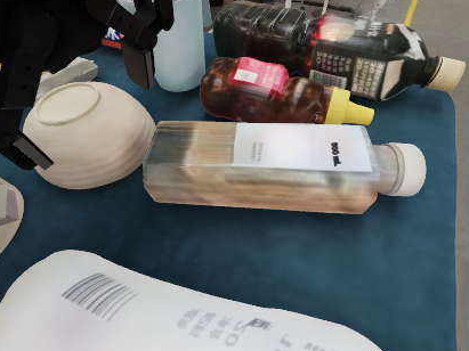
the clear bottle at <294, 174> grip opening ... 65 millimetres
the clear bottle at <294, 174> actual length ... 183 millimetres
depth reading for the dark red bottle at <305, 99> ... 212 millimetres
the clear bottle at <294, 174> depth value ... 157 millimetres
